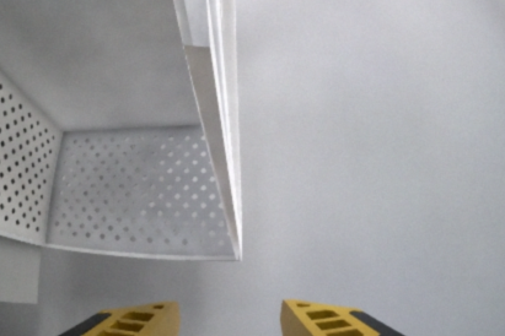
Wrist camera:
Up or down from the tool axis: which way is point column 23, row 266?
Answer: Down
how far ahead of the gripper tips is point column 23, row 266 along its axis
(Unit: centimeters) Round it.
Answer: 20 cm
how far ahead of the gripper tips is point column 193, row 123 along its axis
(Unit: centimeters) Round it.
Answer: 33 cm
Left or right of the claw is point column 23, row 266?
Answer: Left
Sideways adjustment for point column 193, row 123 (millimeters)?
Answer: 57 mm to the left
